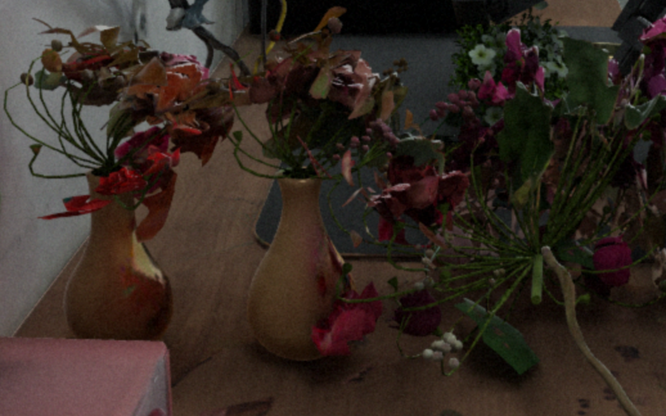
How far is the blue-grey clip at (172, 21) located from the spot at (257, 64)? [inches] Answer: 14.1 inches.
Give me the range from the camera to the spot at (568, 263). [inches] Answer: 39.9 inches.
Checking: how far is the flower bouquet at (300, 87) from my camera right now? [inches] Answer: 33.5 inches.
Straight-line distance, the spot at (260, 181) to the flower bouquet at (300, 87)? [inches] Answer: 13.9 inches.
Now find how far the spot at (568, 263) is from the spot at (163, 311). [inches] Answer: 12.3 inches.
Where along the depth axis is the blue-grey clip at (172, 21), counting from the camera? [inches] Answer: 46.9 inches.
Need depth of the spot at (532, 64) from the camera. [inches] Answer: 36.0 inches.
